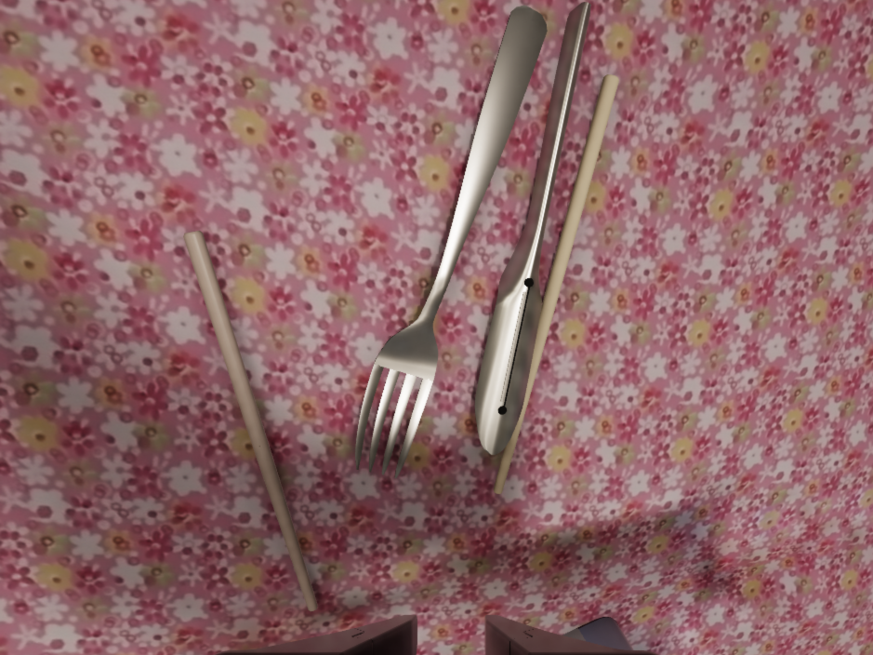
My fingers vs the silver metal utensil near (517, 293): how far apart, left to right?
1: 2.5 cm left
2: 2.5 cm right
2
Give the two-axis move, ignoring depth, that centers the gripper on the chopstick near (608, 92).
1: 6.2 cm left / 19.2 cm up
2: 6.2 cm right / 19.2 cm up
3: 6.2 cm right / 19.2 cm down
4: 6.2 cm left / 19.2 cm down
2
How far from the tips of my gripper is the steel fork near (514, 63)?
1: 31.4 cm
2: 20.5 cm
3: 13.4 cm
2
